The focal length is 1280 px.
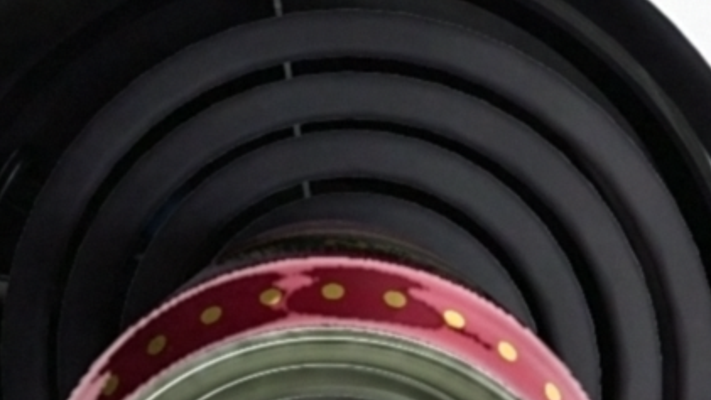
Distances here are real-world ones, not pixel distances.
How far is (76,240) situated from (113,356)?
0.123 meters

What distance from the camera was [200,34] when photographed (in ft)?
0.839

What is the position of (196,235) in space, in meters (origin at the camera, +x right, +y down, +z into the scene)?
(-0.030, 0.007, 0.239)

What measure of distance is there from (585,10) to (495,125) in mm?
29

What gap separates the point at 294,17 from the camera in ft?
0.784

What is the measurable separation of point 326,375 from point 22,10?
0.470ft

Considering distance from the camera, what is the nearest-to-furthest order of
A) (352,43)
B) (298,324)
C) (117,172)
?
(298,324)
(352,43)
(117,172)

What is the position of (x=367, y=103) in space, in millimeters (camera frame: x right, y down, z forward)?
(2, -18, 239)

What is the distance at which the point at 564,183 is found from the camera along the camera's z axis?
0.240 m

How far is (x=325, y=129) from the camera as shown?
267 millimetres

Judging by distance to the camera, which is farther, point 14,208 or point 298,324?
point 14,208

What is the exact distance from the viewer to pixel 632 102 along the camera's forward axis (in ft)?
0.819

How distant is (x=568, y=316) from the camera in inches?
9.47

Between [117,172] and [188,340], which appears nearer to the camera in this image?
[188,340]

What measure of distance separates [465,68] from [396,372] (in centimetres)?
12.4

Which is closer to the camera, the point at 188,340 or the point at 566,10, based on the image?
the point at 188,340

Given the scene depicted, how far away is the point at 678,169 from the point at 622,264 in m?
0.025

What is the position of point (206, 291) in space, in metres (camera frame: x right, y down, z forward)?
(-0.015, 0.009, 0.133)

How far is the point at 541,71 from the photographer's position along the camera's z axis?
24.0 centimetres

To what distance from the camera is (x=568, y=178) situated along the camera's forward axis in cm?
24.0

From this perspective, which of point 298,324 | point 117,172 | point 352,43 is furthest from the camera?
point 117,172

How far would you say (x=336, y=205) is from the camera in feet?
0.786
